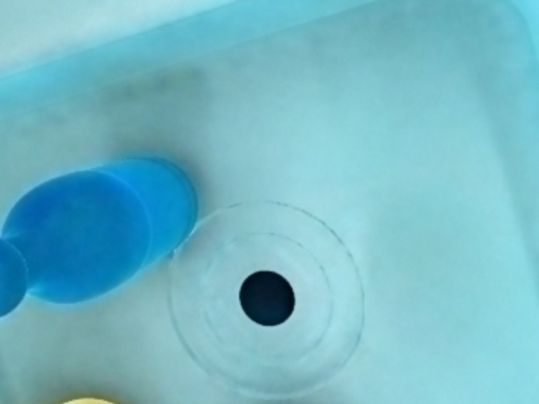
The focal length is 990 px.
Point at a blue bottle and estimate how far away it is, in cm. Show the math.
Position in the image: (126, 226)
Opposite edges: (49, 180), (89, 299)
Apparent size = √((89 − 49)² + (299 − 180)²) = 126 px
Real size ≈ 3.0 cm
Distance from the camera = focal length × real size / apparent size = 990 × 3.0 / 126 = 23.6 cm
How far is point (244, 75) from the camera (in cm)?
29.2
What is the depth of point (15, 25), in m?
0.240
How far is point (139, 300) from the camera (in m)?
0.309
